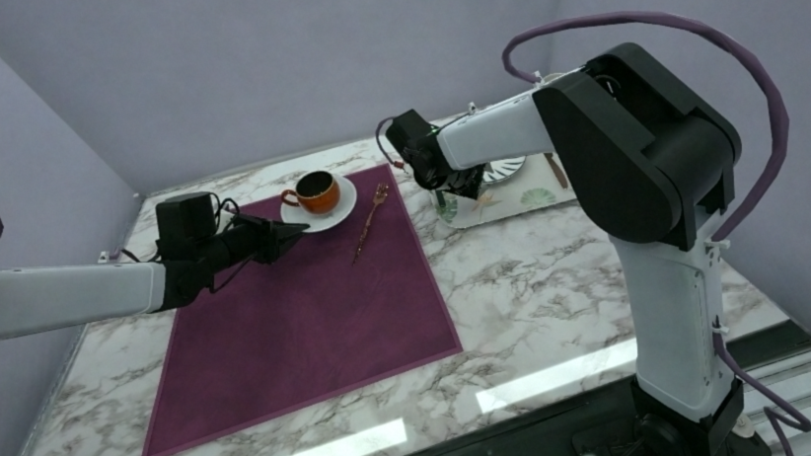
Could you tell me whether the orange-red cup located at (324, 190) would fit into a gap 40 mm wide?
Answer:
no
